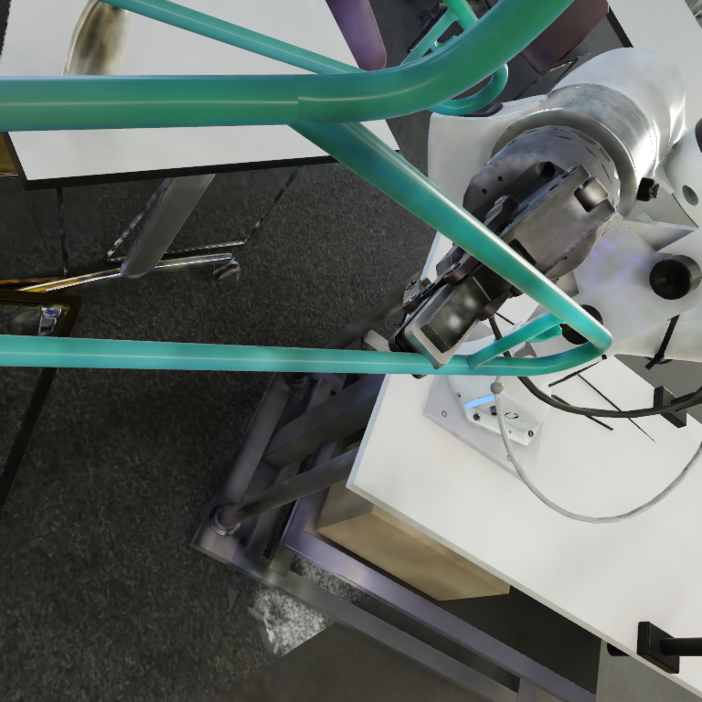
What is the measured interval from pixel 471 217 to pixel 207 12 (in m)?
1.25

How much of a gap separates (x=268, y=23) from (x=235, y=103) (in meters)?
1.34

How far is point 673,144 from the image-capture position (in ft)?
1.46

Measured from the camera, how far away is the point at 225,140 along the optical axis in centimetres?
112.5

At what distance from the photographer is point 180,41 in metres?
1.15

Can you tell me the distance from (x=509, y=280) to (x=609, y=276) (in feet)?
0.71

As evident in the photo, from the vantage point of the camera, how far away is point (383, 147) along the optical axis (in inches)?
5.00

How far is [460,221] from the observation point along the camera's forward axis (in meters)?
0.16

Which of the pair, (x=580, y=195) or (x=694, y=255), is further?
(x=694, y=255)

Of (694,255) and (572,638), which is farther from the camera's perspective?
(572,638)

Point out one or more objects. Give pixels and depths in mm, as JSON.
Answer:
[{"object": "green hanger", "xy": [412, 87], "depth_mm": 110}]

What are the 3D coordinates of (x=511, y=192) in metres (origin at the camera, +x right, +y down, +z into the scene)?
(0.084, -0.083, 0.342)

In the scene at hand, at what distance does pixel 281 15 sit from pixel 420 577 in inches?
47.21

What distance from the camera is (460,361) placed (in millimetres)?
275

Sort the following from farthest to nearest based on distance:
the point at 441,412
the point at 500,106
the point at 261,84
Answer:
1. the point at 441,412
2. the point at 500,106
3. the point at 261,84

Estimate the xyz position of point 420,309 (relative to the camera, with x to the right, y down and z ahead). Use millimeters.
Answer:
(30, -18, 277)

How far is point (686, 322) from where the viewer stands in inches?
32.49

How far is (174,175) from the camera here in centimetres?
106.4
